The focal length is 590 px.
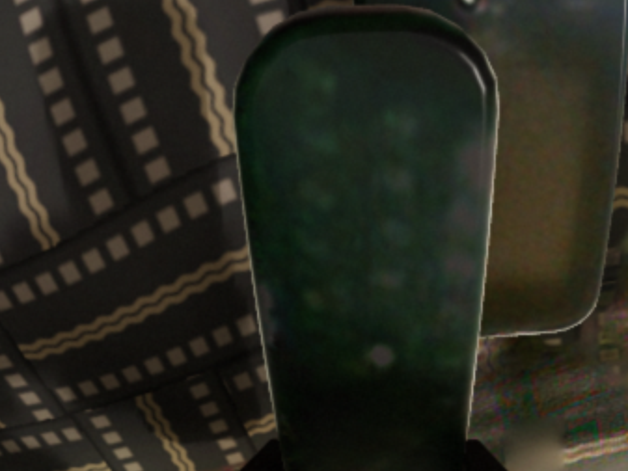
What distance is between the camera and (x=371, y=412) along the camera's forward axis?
0.297ft

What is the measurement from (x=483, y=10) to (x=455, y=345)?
0.213 ft

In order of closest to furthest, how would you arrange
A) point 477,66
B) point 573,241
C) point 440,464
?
point 477,66, point 440,464, point 573,241

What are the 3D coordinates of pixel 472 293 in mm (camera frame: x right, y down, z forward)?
(22, 8, 80)

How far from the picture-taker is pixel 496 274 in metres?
0.136

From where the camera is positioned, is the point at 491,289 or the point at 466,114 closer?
the point at 466,114

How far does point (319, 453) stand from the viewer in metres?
0.095

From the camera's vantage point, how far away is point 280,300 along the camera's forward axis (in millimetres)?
81

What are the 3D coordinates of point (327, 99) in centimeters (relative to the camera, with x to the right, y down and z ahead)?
(0.1, -1.6, 6.8)

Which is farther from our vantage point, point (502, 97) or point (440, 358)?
point (502, 97)

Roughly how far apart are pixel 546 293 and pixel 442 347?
0.214 feet

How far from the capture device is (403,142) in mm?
70

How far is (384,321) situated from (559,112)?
0.064 meters

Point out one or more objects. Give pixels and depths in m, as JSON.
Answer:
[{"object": "dark keypad phone", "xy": [345, 134], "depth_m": 0.070}]

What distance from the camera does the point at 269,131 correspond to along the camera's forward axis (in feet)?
0.230

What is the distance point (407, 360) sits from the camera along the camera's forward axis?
0.280 ft

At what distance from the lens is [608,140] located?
11.6 centimetres

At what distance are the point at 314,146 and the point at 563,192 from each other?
0.076 m
